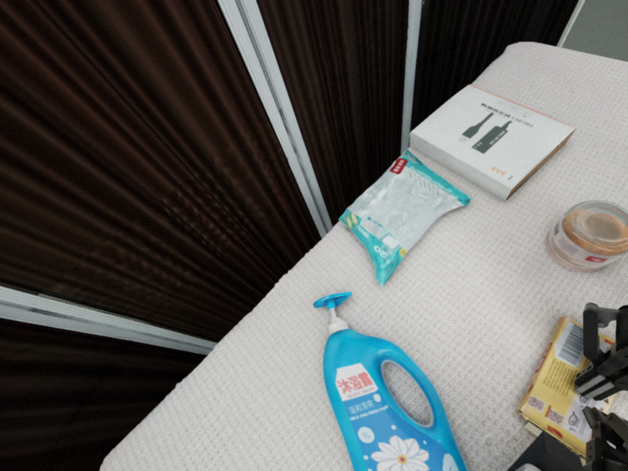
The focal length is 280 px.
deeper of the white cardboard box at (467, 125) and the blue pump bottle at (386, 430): white cardboard box
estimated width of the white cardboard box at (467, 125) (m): 0.218
